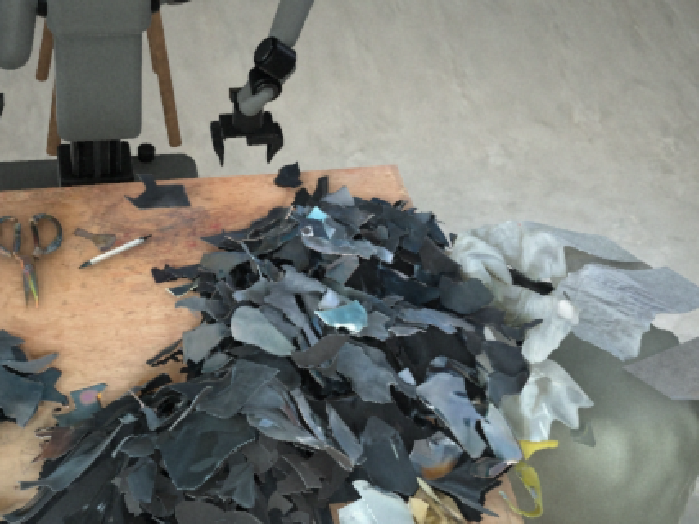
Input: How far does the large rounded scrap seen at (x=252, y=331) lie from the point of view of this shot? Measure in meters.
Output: About 2.70 m.
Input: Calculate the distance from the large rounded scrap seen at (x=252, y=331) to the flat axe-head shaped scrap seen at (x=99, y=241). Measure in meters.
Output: It's about 0.44 m.
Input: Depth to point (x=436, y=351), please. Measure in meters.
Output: Its depth is about 2.82 m.
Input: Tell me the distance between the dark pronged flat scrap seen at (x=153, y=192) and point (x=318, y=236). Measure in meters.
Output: I'd say 0.36 m.
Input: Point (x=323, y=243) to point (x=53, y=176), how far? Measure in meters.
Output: Roughly 1.15 m.
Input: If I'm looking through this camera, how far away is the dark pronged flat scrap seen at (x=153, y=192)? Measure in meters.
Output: Somewhere near 3.11 m.
